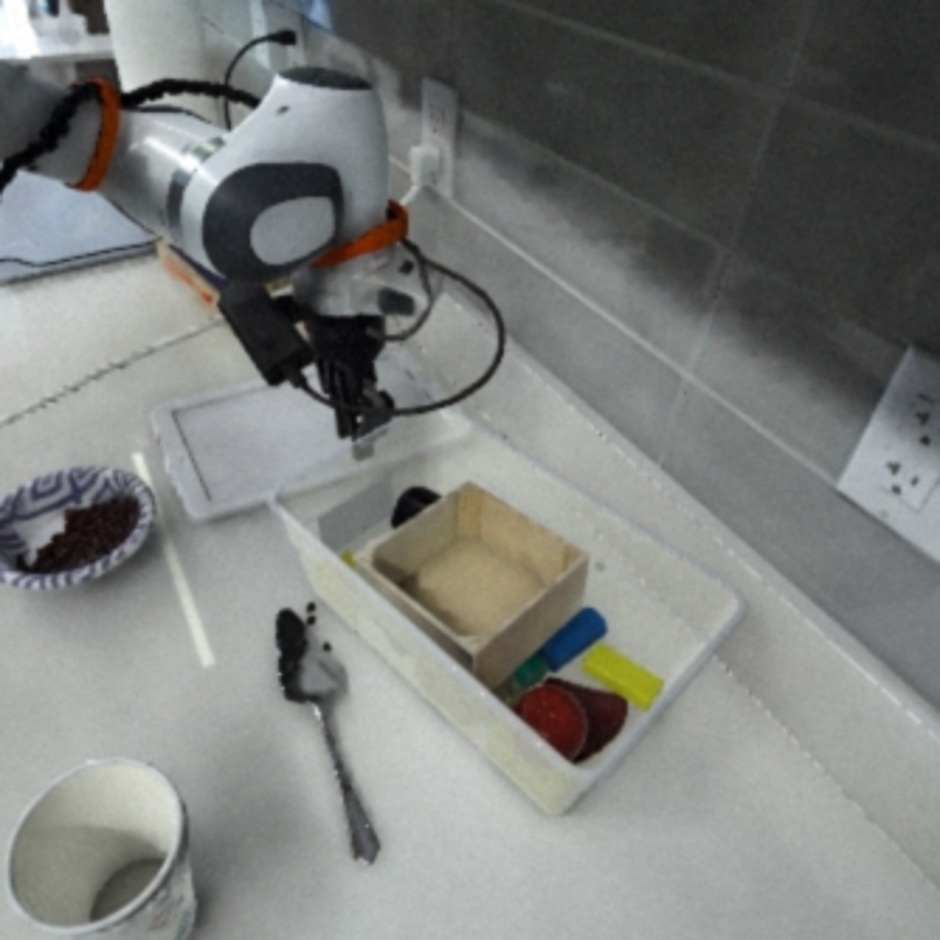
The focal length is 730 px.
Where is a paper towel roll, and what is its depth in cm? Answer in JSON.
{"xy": [159, 29], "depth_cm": 138.8}
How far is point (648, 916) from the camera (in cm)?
47.7
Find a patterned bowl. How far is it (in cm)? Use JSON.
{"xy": [1, 547], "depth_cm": 66.2}
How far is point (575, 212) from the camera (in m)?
0.652
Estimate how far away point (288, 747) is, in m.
0.556
